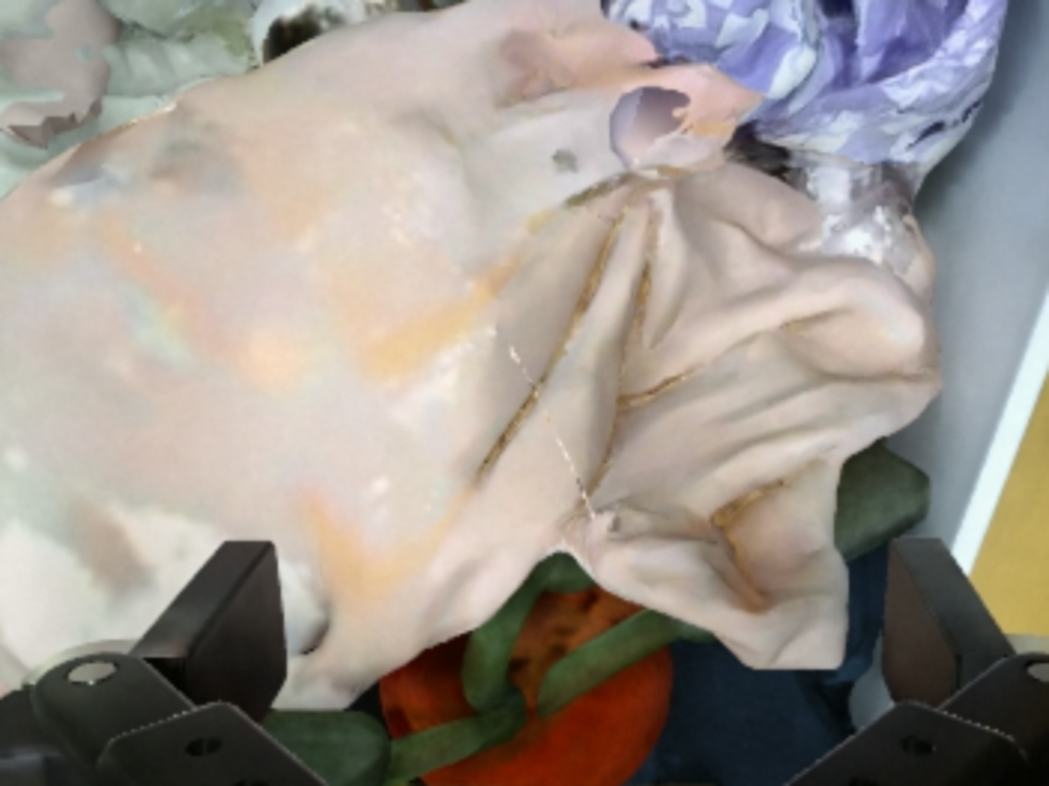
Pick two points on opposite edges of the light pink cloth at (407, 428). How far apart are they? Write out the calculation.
Real span: about 13.8 cm
Endpoints: (407, 11), (407, 662)
Span in pixels = 662 - 11 = 651 px
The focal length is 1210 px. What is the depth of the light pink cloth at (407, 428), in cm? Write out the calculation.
Depth = focal length * real span / span in pixels = 1210 * 13.8 / 651 = 25.6 cm
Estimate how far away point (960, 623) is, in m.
0.143
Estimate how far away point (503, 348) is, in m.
0.240
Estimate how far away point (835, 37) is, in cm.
27.2
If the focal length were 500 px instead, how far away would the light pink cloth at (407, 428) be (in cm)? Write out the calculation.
Depth = focal length * real span / span in pixels = 500 * 13.8 / 651 = 10.6 cm
